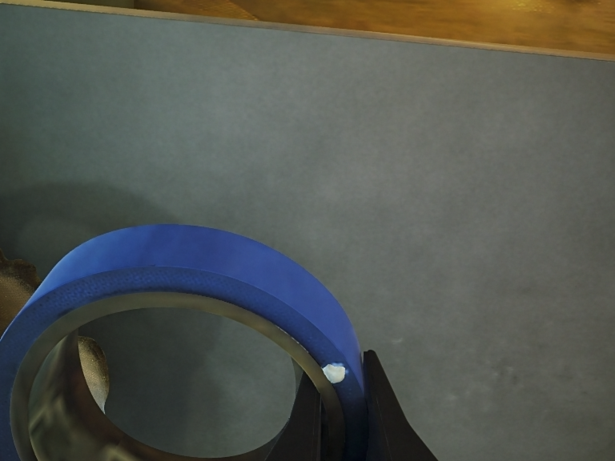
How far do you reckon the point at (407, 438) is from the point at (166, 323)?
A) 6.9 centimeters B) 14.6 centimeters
B
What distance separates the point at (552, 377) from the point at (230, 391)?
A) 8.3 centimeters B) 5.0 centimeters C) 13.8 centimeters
C
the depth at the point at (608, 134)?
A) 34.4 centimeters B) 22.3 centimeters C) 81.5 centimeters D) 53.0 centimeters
B
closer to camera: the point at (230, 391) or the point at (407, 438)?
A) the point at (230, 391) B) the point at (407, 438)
B
